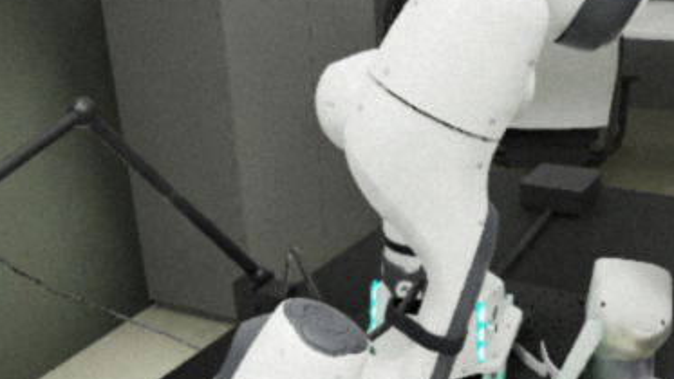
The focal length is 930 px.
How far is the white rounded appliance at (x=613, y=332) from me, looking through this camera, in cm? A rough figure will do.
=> about 104 centimeters
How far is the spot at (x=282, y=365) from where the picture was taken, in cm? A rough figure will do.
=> about 64 centimeters
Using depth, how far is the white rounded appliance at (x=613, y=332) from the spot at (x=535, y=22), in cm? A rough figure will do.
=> about 53 centimeters
